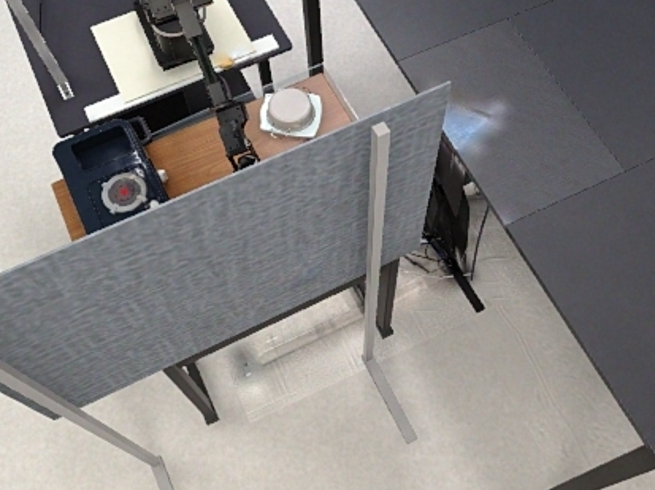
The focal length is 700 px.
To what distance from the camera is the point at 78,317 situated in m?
1.001

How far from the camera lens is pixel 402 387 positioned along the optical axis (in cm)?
186.2

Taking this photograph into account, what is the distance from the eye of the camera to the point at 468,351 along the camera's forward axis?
1.899 m

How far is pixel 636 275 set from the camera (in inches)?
47.13

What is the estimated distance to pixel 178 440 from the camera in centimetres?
182.5

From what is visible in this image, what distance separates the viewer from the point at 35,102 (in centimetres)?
232.0

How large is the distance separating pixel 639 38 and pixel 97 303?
1.176 m

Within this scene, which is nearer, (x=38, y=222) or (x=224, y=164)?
(x=224, y=164)

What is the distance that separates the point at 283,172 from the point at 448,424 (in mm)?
1120

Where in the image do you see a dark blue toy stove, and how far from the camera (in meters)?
[114, 162], 1.342 meters

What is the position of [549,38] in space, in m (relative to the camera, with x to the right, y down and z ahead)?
(0.459, -0.426, 1.430)

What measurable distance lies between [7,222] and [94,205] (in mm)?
981

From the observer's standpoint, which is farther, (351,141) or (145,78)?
(145,78)

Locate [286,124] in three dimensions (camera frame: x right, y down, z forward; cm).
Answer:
(-8.2, -23.9, 138.1)

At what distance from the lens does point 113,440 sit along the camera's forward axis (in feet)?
4.768

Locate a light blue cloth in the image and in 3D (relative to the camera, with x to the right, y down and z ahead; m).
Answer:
(313, 129), at (-0.029, -0.233, 1.401)

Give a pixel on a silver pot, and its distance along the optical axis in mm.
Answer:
(287, 114), 1380 mm

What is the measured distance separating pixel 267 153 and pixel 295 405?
30.12 inches

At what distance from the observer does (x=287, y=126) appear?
4.543 ft

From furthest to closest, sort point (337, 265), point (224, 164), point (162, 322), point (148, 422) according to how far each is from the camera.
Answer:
point (148, 422)
point (224, 164)
point (337, 265)
point (162, 322)
